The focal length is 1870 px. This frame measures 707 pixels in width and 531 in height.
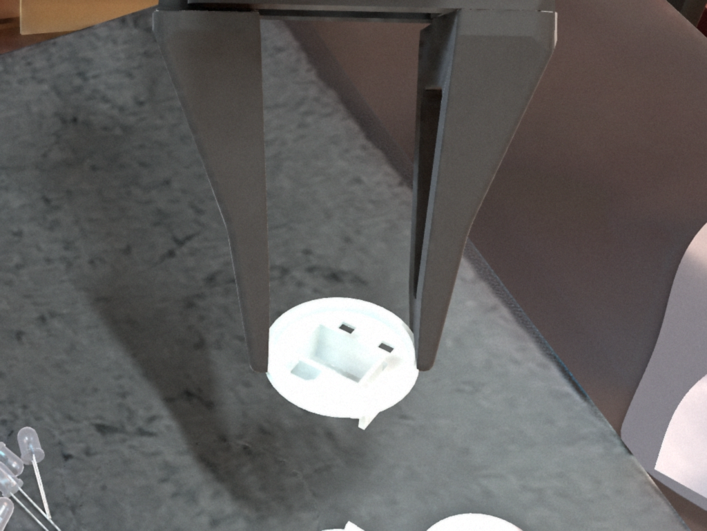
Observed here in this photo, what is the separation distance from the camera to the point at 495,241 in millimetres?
542

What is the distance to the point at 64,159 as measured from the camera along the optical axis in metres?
0.51

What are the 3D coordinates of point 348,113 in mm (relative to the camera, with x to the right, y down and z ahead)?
(-2, -44, 541)

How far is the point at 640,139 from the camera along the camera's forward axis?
1.917ft

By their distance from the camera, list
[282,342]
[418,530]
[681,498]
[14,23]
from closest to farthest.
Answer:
1. [282,342]
2. [418,530]
3. [681,498]
4. [14,23]

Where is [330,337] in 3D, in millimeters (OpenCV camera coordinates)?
(-5, 16, 405)

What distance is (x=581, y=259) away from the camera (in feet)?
1.78

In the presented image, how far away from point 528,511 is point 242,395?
0.08m

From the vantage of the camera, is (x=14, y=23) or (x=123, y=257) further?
(x=14, y=23)

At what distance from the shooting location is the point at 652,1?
632 millimetres

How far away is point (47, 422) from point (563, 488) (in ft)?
0.42

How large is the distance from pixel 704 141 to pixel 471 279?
119mm

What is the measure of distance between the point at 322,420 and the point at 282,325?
0.08 meters

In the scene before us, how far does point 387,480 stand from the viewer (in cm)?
46.6

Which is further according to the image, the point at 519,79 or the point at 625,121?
the point at 625,121

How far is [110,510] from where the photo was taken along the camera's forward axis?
1.457 feet

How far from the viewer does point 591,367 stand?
1.696 ft
